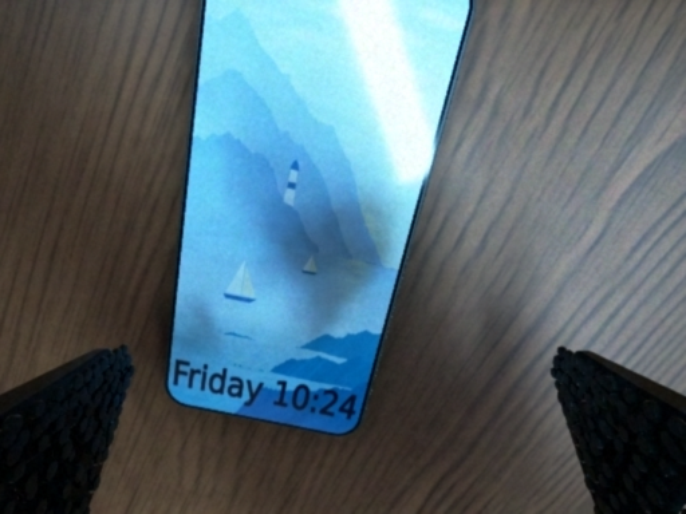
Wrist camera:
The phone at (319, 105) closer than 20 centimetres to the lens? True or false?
true
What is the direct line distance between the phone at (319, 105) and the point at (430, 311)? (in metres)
~0.081 metres
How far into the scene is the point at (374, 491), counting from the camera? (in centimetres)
~18.7 centimetres
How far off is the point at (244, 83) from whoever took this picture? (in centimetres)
~12.9 centimetres
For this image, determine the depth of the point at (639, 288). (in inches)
~6.1 inches
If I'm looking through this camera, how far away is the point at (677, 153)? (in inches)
~5.6 inches
